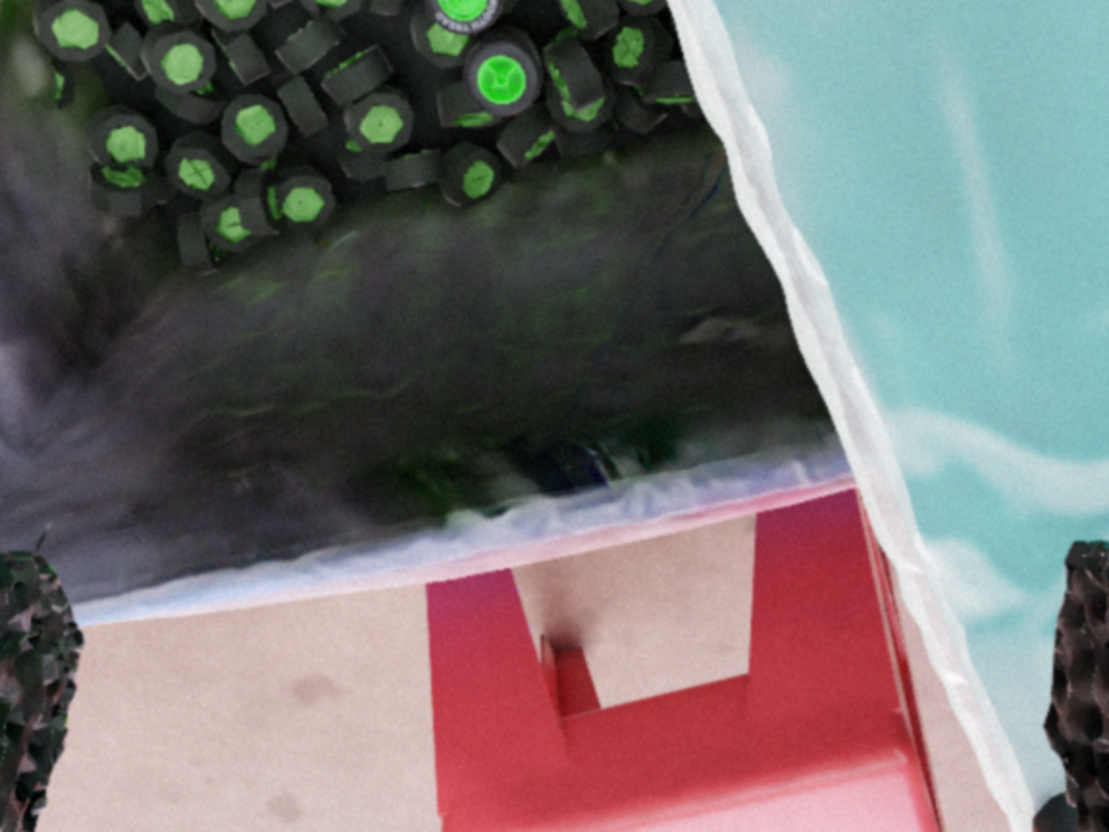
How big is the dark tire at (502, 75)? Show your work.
Real size: about 5.1 cm
Edges: (485, 111), (521, 38)
Apparent size = sqrt((521 - 485)^2 + (111 - 38)^2) = 81 px
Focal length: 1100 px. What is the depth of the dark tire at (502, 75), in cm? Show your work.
Depth = focal length * real size / apparent size = 1100 * 5.1 / 81 = 69.3 cm
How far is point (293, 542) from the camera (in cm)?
54.3
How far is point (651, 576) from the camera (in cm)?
110.6
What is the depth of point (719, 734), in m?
0.61
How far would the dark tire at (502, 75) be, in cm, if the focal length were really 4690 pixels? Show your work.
Depth = focal length * real size / apparent size = 4690 * 5.1 / 81 = 295.3 cm
